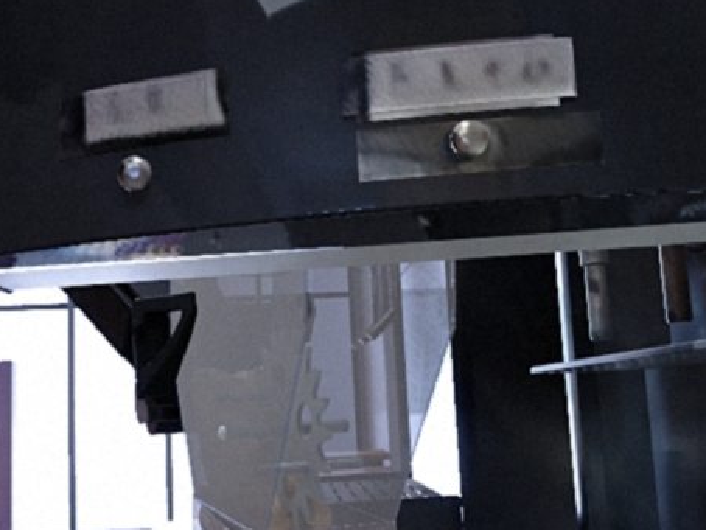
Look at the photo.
1. From the spot at pixel (433,255), how far is the spot at pixel (342,62) (inches)?
About 3.0 in
2. Tell me the distance from the viewpoint to the spot at pixel (30,39). [inches]
About 7.9 in
3. How much distance separates the camera from the spot at pixel (433,255) (inches)?
About 9.3 in
4. camera to the spot at pixel (577,41) distance pls
[inches]
About 7.1 in
5. If I'm looking through this camera, how far away is the spot at pixel (342,62) (inches)?
About 7.1 in
